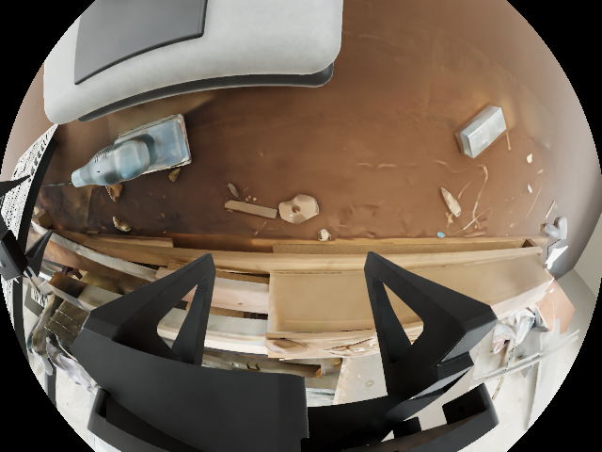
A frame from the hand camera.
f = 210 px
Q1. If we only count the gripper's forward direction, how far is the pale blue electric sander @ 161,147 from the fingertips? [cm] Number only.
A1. 26.5

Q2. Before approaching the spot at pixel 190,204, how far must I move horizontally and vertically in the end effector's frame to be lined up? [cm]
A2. left by 22.7 and down by 10.2

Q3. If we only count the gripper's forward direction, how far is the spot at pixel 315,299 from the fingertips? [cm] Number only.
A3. 15.8

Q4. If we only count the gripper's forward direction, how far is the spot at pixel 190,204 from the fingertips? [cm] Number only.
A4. 30.6

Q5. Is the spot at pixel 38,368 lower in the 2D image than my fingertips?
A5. yes

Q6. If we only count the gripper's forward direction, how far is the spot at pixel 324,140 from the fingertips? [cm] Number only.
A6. 30.7

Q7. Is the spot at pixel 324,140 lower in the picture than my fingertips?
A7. no

